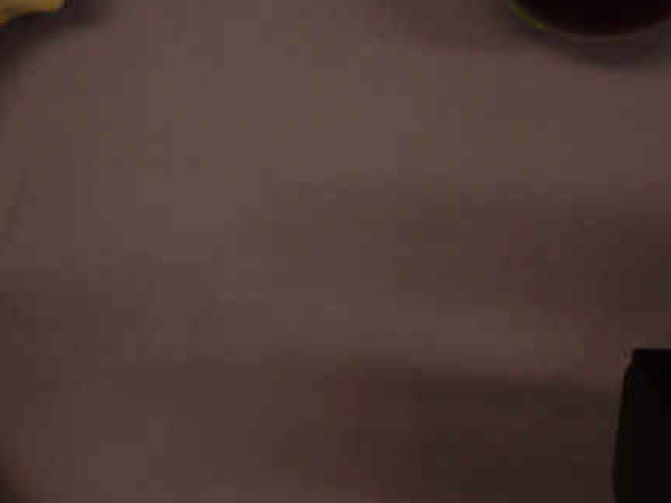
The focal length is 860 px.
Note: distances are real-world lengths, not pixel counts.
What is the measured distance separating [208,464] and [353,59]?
0.388 ft

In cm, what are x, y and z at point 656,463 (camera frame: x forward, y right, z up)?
(9.8, 3.7, -2.4)

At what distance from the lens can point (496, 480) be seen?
0.803ft

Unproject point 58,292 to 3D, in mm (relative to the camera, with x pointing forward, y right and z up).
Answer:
(233, -75, -11)

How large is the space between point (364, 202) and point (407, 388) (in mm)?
54

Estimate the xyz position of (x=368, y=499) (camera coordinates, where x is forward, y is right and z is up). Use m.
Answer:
(0.244, 0.010, -0.071)

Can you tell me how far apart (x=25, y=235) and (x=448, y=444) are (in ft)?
0.42

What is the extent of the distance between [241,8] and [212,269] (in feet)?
0.23

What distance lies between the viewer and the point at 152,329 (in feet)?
0.77

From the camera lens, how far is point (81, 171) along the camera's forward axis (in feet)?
0.75

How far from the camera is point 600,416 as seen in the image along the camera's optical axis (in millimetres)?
243

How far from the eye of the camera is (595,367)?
24.1 centimetres

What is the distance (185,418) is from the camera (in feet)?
0.79

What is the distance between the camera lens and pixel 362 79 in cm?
22.8

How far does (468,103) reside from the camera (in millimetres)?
229

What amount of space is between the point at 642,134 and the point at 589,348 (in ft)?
0.20

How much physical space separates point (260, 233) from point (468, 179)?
5.8 cm

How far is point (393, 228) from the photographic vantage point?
234 millimetres
